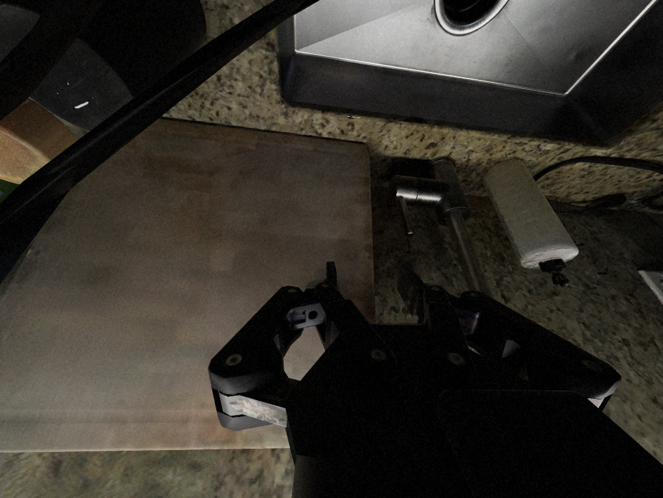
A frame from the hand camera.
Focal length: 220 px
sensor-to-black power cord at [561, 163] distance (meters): 0.365
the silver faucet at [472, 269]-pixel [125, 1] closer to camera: pixel [125, 1]
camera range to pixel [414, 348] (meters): 0.084
